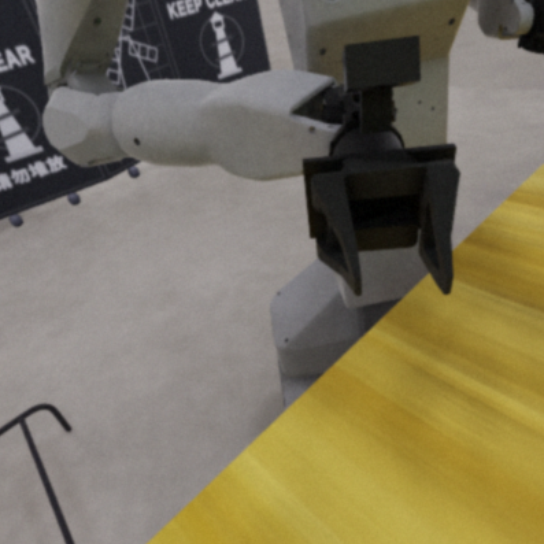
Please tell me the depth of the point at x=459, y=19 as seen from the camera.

Its depth is about 49.1cm.

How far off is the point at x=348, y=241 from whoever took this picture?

The camera is 25.2cm from the point at x=348, y=241.

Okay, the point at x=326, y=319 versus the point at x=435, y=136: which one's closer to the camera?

Closer: the point at x=435, y=136

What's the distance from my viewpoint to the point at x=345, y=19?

I'd say 46.0cm.

